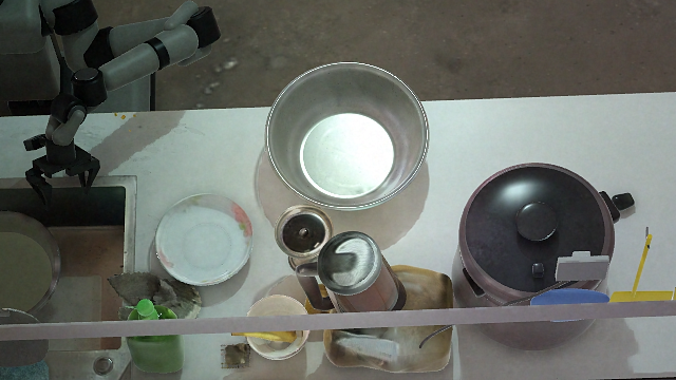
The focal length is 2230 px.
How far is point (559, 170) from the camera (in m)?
4.210
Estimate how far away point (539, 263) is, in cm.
410.3
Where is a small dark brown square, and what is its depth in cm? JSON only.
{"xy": [238, 357], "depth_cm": 437.6}
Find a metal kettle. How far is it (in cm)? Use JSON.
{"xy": [375, 289], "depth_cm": 414.0}
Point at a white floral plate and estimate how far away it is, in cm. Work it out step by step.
Location: (201, 228)
Edges: (154, 239), (253, 239)
Size in the image = 253 − 154 = 99 px
True size ≈ 19.8 cm
Distance = focal length × true size / size in the image = 2230 × 19.8 / 99 = 446.0 cm
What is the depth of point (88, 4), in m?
4.567
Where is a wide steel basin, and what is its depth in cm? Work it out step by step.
Location: (368, 129)
Edges: (264, 136), (429, 136)
Size in the image = 429 − 264 = 165 px
True size ≈ 33.1 cm
Distance = focal length × true size / size in the image = 2230 × 33.1 / 165 = 447.4 cm
